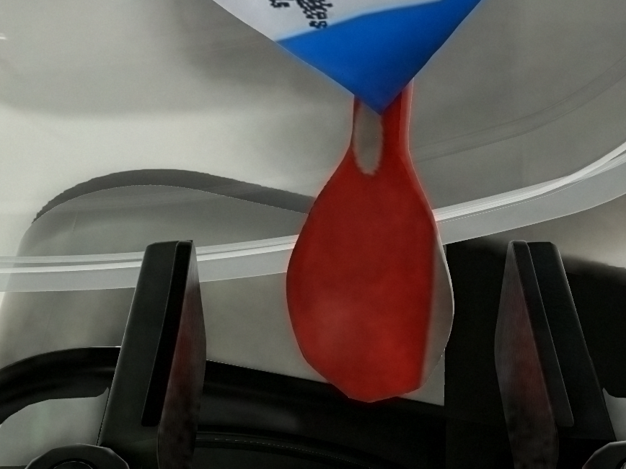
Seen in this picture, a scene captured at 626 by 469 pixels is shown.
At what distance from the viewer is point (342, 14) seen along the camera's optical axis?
11.9 centimetres

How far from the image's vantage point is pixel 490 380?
211 millimetres

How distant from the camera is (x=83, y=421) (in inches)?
4.67

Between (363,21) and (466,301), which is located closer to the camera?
(363,21)

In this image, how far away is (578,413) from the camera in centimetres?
11.5

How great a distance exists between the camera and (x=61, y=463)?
0.349ft

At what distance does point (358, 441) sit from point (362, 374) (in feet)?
0.18

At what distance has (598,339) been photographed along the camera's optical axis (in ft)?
0.73

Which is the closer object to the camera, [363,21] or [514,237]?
[363,21]

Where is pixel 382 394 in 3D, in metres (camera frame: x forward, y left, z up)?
(0.159, -0.010, -0.024)

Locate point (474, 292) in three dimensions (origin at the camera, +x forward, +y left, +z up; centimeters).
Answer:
(22.3, -3.4, -1.2)

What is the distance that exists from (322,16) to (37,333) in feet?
0.36

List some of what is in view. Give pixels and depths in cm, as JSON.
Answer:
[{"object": "red spoon", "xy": [397, 320], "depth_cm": 15.6}]

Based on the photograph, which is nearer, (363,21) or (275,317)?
(363,21)

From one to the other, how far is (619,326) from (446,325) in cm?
9.0

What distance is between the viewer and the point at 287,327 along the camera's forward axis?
8.11 inches

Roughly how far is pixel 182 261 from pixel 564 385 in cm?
5.0

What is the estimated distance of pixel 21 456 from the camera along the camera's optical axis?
0.12 m
